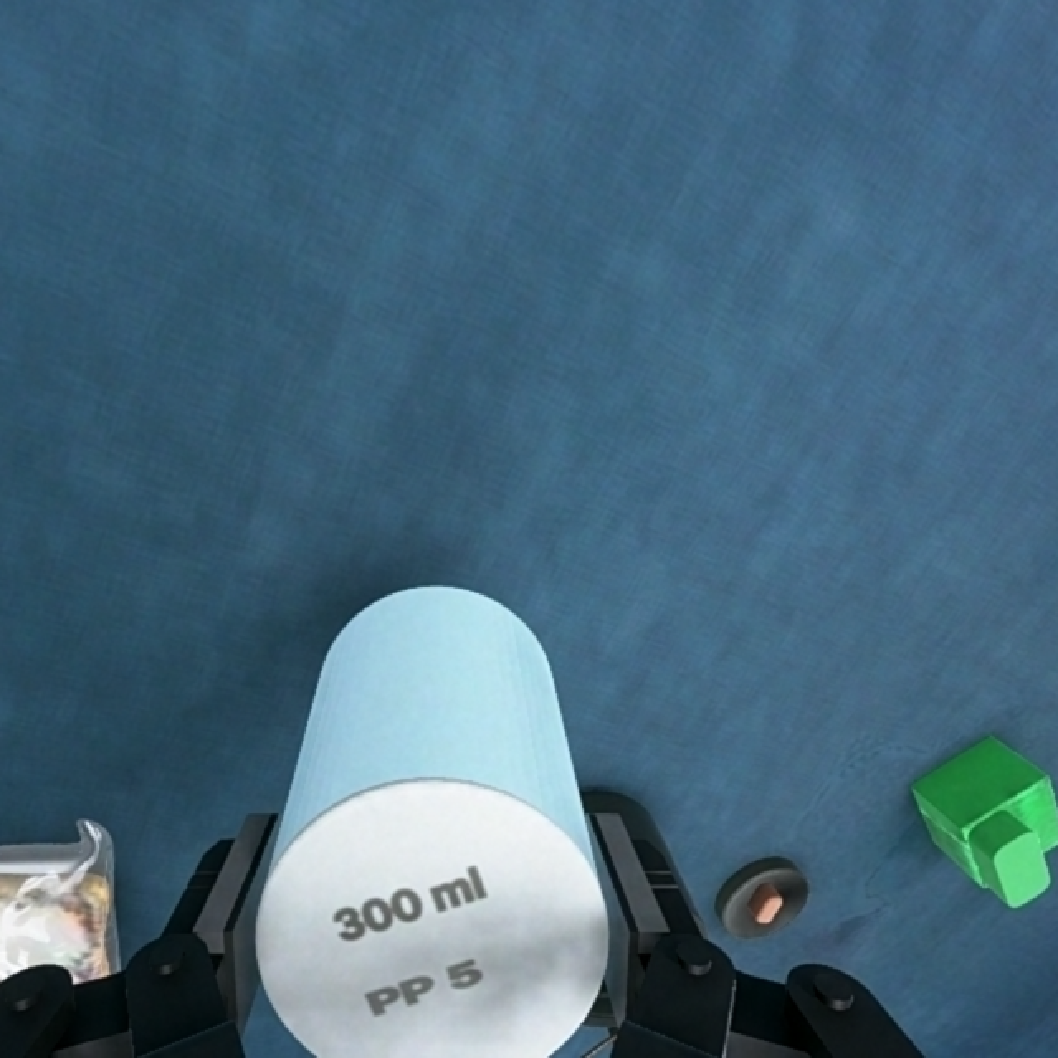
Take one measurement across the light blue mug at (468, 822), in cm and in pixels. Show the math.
Actual size ~ 5.7 cm
Edges: (281, 822), (585, 822)
Size in pixels = 585 - 281 = 304 px
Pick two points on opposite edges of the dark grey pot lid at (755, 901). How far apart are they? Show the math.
Actual size ~ 5.6 cm
Edges: (722, 924), (801, 871)
Size in pixels = sqrt((801 - 722)**2 + (924 - 871)**2) = 95 px
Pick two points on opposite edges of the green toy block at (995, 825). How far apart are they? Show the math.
Actual size ~ 7.1 cm
Edges: (949, 855), (1052, 791)
Size in pixels = sqrt((1052 - 949)**2 + (855 - 791)**2) = 121 px
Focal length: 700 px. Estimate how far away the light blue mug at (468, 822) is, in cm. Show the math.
Depth = focal length * actual size / size in pixels = 700 * 5.7 / 304 = 13.1 cm
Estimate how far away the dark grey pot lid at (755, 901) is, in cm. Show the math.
Depth = focal length * actual size / size in pixels = 700 * 5.6 / 95 = 41.3 cm
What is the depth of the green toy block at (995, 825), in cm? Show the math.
Depth = focal length * actual size / size in pixels = 700 * 7.1 / 121 = 41.1 cm
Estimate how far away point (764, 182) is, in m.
0.266
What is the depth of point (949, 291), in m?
0.299
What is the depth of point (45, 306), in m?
0.232
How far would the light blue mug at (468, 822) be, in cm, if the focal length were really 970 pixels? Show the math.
Depth = focal length * actual size / size in pixels = 970 * 5.7 / 304 = 18.2 cm
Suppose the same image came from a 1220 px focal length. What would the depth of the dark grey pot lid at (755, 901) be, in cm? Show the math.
Depth = focal length * actual size / size in pixels = 1220 * 5.6 / 95 = 71.9 cm
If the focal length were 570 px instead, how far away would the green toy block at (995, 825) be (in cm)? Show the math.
Depth = focal length * actual size / size in pixels = 570 * 7.1 / 121 = 33.4 cm
